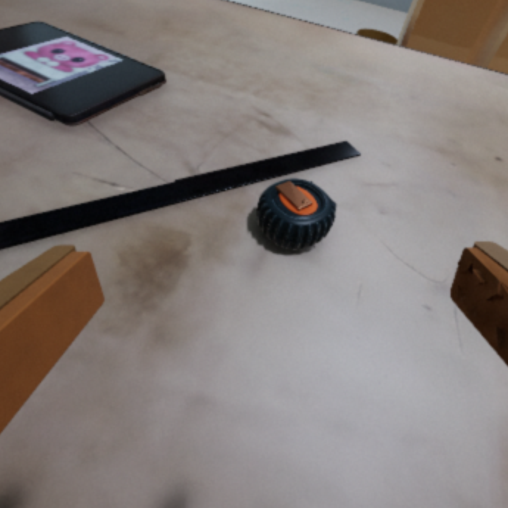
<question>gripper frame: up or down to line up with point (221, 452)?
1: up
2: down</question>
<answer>2</answer>
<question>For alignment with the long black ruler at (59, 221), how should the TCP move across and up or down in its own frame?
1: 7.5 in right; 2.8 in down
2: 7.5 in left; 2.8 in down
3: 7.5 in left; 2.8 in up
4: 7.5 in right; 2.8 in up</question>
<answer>2</answer>
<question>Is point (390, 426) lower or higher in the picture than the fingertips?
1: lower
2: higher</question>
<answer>1</answer>
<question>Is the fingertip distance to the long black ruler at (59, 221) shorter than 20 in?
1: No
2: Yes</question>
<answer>2</answer>
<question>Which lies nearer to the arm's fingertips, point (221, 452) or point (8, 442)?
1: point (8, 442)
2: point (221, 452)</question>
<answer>2</answer>
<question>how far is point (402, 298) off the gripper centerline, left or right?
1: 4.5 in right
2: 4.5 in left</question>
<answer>1</answer>
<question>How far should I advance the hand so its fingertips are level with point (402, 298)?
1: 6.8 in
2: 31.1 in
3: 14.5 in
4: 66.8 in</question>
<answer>1</answer>
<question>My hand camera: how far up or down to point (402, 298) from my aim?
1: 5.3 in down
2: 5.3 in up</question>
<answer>1</answer>
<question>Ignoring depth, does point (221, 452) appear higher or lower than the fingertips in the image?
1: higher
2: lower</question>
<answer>2</answer>
